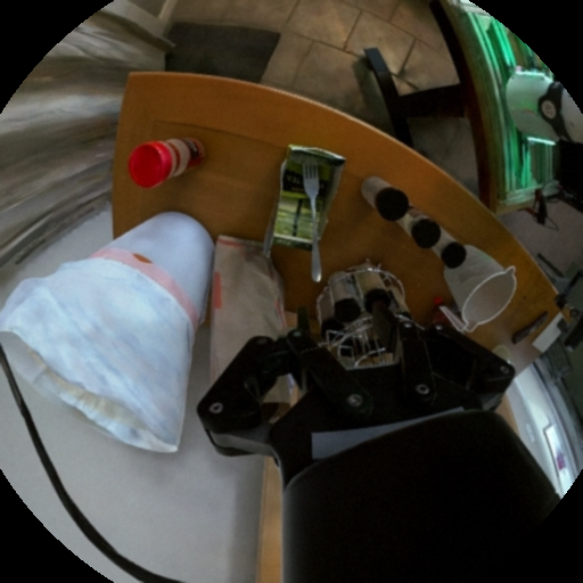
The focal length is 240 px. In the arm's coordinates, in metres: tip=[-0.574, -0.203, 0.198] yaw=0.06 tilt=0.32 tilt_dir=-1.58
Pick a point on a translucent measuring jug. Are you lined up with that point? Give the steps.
Translucent measuring jug: pixel (477, 273)
Spot straight below the gripper: (317, 216)
Offset right in the image ≈ 0.281 m
Offset up in the image ≈ -0.072 m
Image right, in the arm's axes = (cos(yaw), sin(yaw)) = (cos(0.06), sin(0.06)) = (0.998, 0.060)
Image up, in the arm's axes = (-sin(yaw), cos(yaw)) = (-0.060, 0.998)
Move = offset right * image right + offset up * image up = 0.281 * (0.998, 0.060) + (-0.072) * (-0.060, 0.998) = (0.285, -0.055) m
New position = tip + move = (-0.574, -0.203) + (0.285, -0.055) = (-0.289, -0.258) m
Distance to move = sqrt(0.285^2 + (-0.055)^2) = 0.290 m
Lined up (within 0.02 m)? 0.290 >= 0.02, so no
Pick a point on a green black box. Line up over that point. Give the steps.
Green black box: pixel (286, 216)
Spot straight below the gripper: (317, 216)
Offset right in the image ≈ -0.046 m
Offset up in the image ≈ 0.004 m
Image right, in the arm's axes = (cos(yaw), sin(yaw)) = (cos(0.06), sin(0.06)) = (0.998, 0.060)
Image up, in the arm's axes = (-sin(yaw), cos(yaw)) = (-0.060, 0.998)
Move = offset right * image right + offset up * image up = -0.046 * (0.998, 0.060) + 0.004 * (-0.060, 0.998) = (-0.046, 0.001) m
New position = tip + move = (-0.574, -0.203) + (-0.046, 0.001) = (-0.620, -0.202) m
Distance to move = sqrt((-0.046)^2 + 0.001^2) = 0.046 m
Lined up already (within 0.02 m)? 0.046 >= 0.02, so no
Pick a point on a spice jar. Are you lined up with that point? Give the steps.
Spice jar: pixel (345, 308)
Spot straight below the gripper: (317, 216)
Offset right in the image ≈ 0.038 m
Offset up in the image ≈ -0.123 m
Image right, in the arm's axes = (cos(yaw), sin(yaw)) = (cos(0.06), sin(0.06)) = (0.998, 0.060)
Image up, in the arm's axes = (-sin(yaw), cos(yaw)) = (-0.060, 0.998)
Move = offset right * image right + offset up * image up = 0.038 * (0.998, 0.060) + (-0.123) * (-0.060, 0.998) = (0.045, -0.120) m
New position = tip + move = (-0.574, -0.203) + (0.045, -0.120) = (-0.529, -0.323) m
Distance to move = sqrt(0.045^2 + (-0.120)^2) = 0.128 m
Lined up (within 0.02 m)? 0.128 >= 0.02, so no
